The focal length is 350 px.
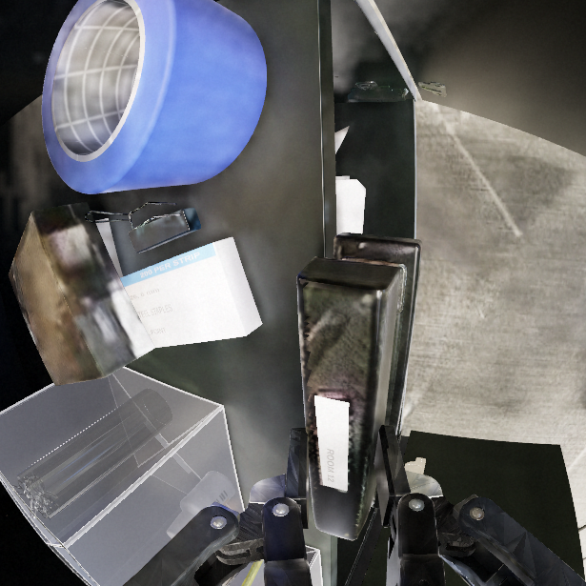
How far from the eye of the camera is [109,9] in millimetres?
116

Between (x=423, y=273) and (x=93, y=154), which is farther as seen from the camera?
(x=423, y=273)

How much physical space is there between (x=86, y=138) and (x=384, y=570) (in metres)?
0.533

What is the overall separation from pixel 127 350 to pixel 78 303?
0.143 ft

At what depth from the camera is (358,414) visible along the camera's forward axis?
114 mm

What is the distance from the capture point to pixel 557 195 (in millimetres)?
473

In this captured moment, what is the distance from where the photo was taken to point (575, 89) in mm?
173

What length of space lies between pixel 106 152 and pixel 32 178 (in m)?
0.269

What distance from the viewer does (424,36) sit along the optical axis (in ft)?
0.669

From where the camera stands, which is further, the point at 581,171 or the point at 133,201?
the point at 581,171

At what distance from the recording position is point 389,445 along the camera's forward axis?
0.400 ft

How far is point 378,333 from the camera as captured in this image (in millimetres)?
98

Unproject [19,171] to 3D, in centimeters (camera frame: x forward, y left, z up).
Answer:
(31.0, 32.3, 13.3)

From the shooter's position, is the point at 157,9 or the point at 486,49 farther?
the point at 486,49

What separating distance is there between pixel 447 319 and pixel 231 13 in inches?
24.67

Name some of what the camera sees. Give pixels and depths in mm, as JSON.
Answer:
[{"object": "blue tape roll", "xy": [123, 92], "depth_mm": 177}, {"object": "binder clip", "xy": [172, 229], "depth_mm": 201}, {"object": "cardboard box", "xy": [64, 246], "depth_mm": 198}, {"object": "long black block", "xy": [366, 289], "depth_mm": 94}]

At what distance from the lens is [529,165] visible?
48.1cm

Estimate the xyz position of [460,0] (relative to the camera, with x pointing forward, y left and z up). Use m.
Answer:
(0.130, -0.090, 0.161)
